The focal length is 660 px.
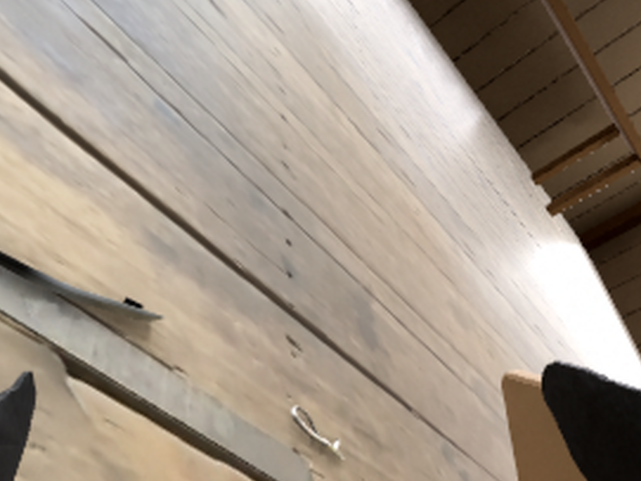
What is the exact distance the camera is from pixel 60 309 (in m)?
0.371

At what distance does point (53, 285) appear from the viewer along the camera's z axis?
0.365m

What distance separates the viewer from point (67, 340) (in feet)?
1.187

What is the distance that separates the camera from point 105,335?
1.281ft

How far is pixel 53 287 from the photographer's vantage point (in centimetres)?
36.8
